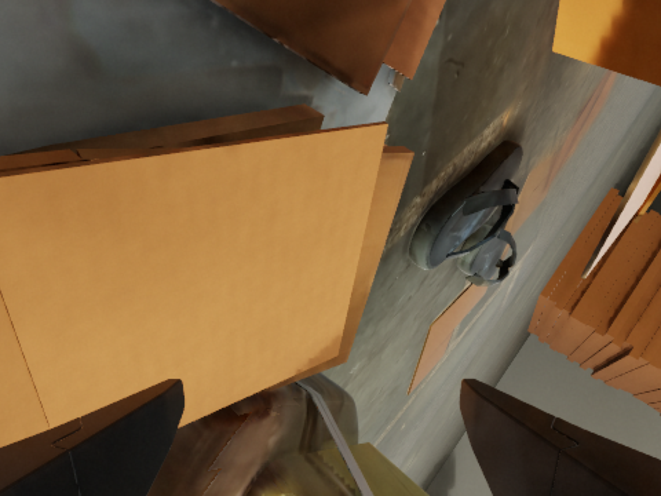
The sheet at (445, 331) is at a depth of 106 centimetres.
The dark grey slipper at (467, 219) is at a depth of 64 centimetres.
The surface at (320, 39) is at a depth of 22 centimetres.
The surface at (236, 199) is at a depth of 19 centimetres.
